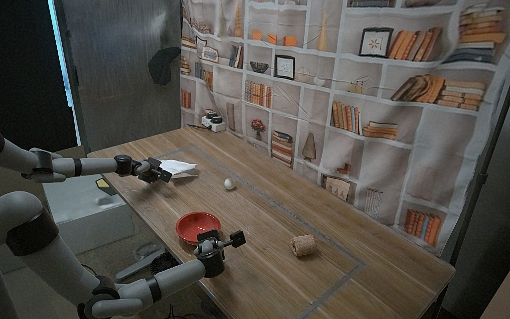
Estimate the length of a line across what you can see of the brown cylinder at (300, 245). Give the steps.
Real size ≈ 9.1 cm
Endpoints: (290, 248), (315, 242)
Size in the image = √((315 − 290)² + (248 − 242)²) = 26 px
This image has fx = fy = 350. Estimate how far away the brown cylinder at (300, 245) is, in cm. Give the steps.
Depth = focal length × real size / size in the image = 350 × 9.1 / 26 = 122.5 cm
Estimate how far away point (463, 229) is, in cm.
124.1
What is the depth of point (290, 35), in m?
1.52
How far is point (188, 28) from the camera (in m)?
1.97
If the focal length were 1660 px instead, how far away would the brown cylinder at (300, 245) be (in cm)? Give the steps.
Depth = focal length × real size / size in the image = 1660 × 9.1 / 26 = 581.0 cm
